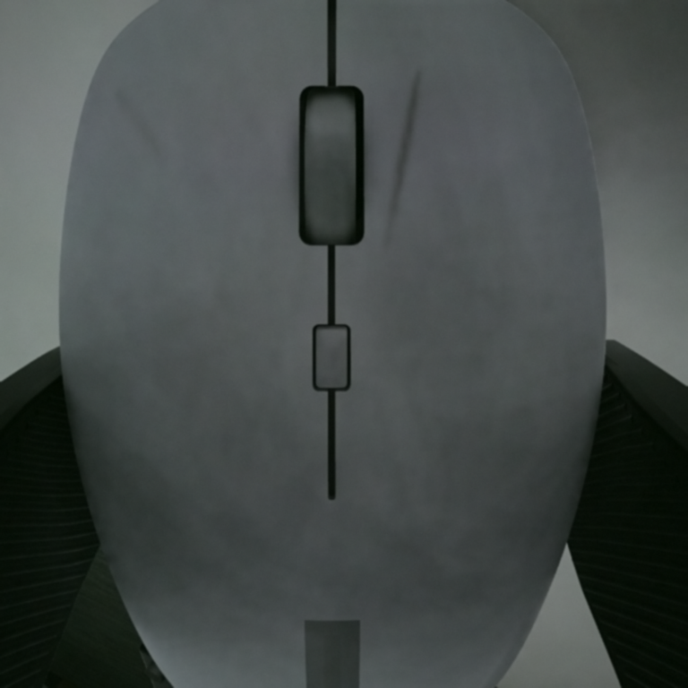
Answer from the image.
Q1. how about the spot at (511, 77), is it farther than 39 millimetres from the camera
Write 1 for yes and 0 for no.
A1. 1

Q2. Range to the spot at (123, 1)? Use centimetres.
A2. It's about 14.5 centimetres away.

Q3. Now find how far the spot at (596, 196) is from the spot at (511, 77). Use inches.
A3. approx 0.6 inches

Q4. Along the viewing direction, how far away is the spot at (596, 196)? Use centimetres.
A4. Maybe 7.1 centimetres.

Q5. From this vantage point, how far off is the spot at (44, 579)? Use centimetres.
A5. Maybe 7.2 centimetres.

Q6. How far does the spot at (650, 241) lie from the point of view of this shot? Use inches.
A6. Maybe 5.1 inches.

